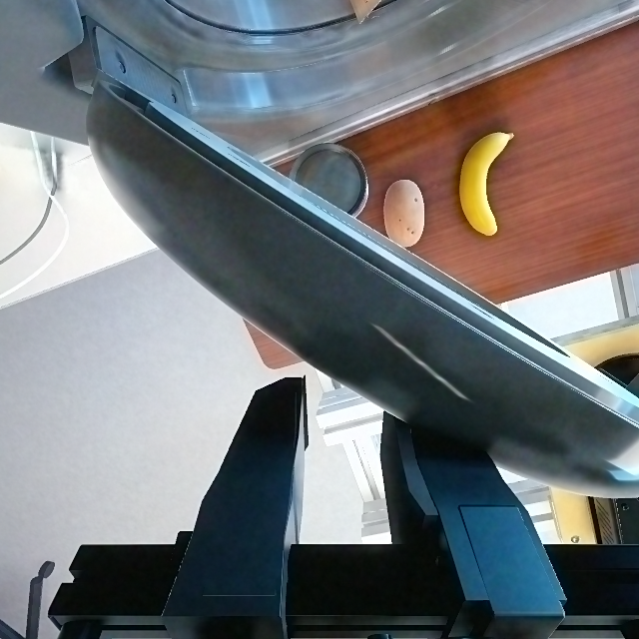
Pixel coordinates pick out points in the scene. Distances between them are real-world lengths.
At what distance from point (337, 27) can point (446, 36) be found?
75 millimetres

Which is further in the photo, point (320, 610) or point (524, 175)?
point (524, 175)

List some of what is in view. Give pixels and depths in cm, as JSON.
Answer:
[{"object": "yellow banana", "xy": [476, 200], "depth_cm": 35.2}, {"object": "washing machine door", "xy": [214, 204], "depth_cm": 7.0}, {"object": "light brown potato", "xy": [398, 223], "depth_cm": 35.4}]

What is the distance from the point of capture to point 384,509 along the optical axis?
0.473 meters

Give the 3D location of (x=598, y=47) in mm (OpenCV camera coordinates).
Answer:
(238, -232, 337)

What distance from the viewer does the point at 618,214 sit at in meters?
0.366

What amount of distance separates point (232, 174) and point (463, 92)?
14.00 inches

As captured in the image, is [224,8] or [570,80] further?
[570,80]

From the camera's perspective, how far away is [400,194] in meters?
0.349

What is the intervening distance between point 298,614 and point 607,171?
0.438 metres

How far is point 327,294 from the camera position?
66 millimetres

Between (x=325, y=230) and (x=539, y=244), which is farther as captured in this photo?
(x=539, y=244)

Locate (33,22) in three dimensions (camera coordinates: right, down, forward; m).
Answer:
(-0.085, -0.089, 0.117)

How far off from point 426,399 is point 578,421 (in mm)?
27

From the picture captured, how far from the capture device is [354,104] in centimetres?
30.9

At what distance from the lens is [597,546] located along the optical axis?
0.068 meters

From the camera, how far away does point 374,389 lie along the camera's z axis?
0.073 meters

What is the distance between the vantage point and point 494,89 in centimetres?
35.3
